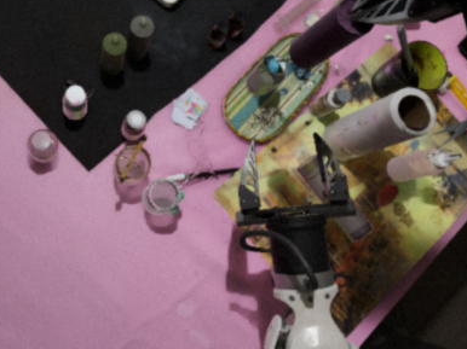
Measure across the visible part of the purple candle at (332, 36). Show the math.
Actual span ≈ 3.8 cm
Edge pixels: (320, 18), (341, 49)
Span in the image = √((341 − 320)² + (49 − 18)²) = 37 px
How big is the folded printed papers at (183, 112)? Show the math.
Actual span ≈ 6.7 cm
Edge pixels: (176, 124), (197, 93)
Span in the image = √((197 − 176)² + (124 − 93)²) = 37 px
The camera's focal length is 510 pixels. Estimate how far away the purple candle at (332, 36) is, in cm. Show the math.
Depth = focal length × actual span / span in the image = 510 × 3.8 / 37 = 52.4 cm
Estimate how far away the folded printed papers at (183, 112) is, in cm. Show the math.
Depth = focal length × actual span / span in the image = 510 × 6.7 / 37 = 92.4 cm
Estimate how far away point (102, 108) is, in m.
0.84
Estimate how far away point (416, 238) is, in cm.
88.4
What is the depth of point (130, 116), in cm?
77.6
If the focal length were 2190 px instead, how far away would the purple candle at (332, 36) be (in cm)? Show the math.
Depth = focal length × actual span / span in the image = 2190 × 3.8 / 37 = 224.9 cm
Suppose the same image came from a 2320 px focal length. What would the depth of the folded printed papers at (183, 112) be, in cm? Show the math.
Depth = focal length × actual span / span in the image = 2320 × 6.7 / 37 = 420.1 cm
